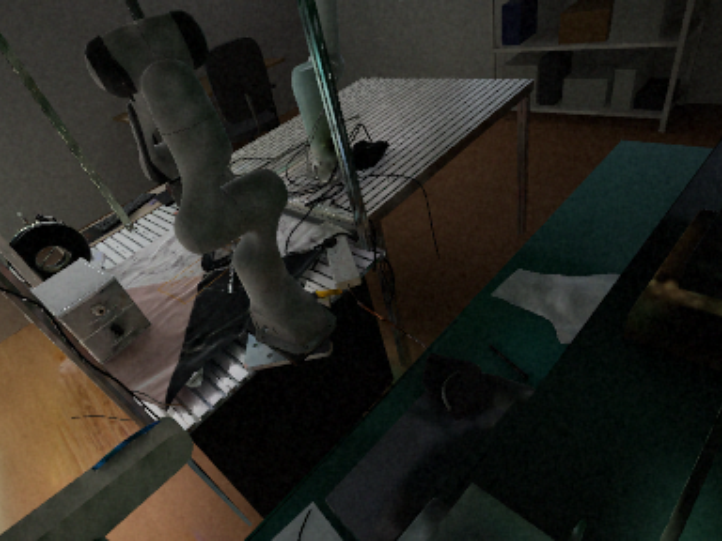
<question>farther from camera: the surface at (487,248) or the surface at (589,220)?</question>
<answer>That's the surface at (487,248).</answer>
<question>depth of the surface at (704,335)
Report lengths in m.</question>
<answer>Around 0.47 m.</answer>
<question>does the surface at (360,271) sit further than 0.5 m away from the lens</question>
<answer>Yes.</answer>
